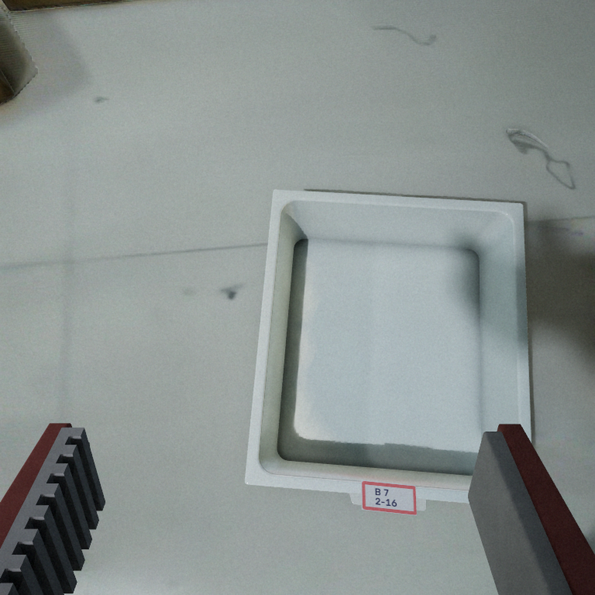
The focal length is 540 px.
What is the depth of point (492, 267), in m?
0.586
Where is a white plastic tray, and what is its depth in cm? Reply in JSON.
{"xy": [350, 318], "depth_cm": 61.0}
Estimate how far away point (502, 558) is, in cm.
8.7
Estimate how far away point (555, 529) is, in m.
0.078
